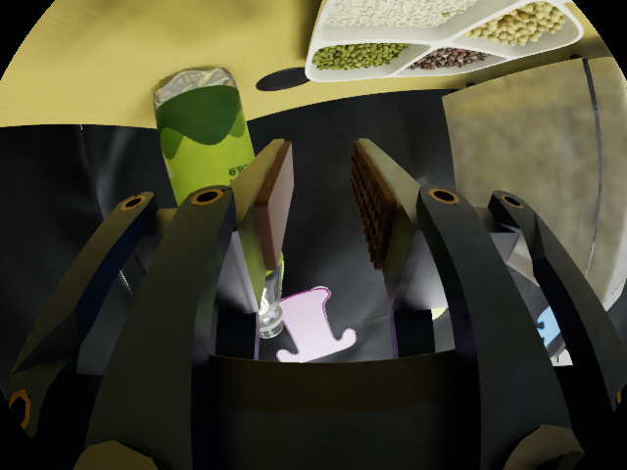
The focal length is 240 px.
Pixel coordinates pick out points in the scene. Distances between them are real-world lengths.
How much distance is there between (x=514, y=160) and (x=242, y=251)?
293 millimetres

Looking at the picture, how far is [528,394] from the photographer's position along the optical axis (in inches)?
0.43

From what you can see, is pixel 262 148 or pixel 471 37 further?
pixel 262 148

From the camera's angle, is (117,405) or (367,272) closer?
(117,405)

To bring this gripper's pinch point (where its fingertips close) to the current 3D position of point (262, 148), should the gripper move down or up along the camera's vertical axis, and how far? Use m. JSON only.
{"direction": "up", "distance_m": 0.160}

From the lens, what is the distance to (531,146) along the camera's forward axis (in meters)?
0.16

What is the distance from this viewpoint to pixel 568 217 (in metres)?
0.13

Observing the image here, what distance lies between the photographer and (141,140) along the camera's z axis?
0.40m

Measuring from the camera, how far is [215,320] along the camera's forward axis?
61.3cm

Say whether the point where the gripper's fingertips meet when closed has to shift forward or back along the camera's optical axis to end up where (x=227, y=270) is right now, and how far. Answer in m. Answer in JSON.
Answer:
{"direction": "back", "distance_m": 0.053}

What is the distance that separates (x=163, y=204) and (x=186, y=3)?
0.50m

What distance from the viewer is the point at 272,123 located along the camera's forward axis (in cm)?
48.4

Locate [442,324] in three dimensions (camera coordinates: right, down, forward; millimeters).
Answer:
(443, 308, 707)

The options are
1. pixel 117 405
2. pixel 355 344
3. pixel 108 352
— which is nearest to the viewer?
pixel 117 405

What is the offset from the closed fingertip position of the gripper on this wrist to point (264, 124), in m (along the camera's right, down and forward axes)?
(-0.111, -0.211, 0.384)

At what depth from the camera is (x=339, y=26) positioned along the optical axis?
0.09 metres

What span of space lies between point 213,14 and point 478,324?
12.9 cm

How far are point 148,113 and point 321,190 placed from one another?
1.284 feet

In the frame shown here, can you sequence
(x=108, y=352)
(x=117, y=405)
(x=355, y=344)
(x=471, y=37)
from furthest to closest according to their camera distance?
(x=355, y=344), (x=108, y=352), (x=471, y=37), (x=117, y=405)

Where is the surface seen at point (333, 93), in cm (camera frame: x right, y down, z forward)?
(2.7, -19.2, 28.7)

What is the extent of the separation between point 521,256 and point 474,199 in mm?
112

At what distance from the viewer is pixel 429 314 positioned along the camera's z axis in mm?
50

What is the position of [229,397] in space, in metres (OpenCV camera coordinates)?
(-0.008, 0.015, 0.018)

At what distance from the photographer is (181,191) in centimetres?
13.1

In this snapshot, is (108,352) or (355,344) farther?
(355,344)

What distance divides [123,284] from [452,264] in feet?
2.40

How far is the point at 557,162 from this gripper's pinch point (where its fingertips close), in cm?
22.6
